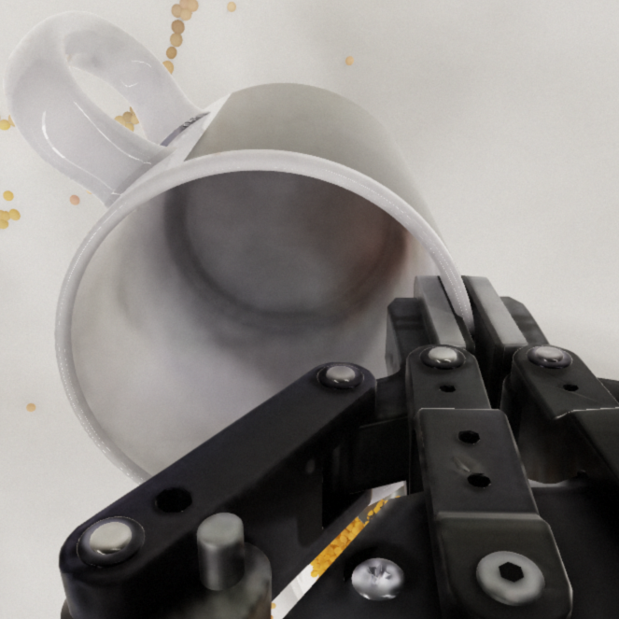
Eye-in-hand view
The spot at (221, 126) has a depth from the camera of 161 mm.
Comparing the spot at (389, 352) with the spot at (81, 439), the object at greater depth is the spot at (81, 439).
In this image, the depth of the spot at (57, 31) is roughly 154 mm.
